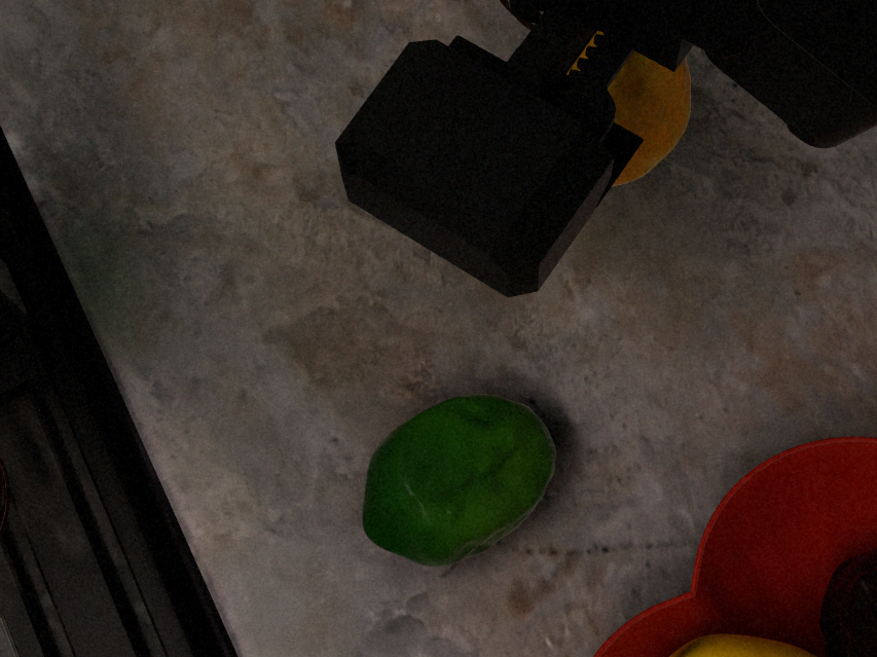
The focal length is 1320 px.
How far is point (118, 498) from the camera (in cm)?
47.7
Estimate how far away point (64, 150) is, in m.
0.516
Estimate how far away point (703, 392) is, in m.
0.463
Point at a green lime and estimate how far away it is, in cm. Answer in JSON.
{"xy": [430, 478], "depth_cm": 41.8}
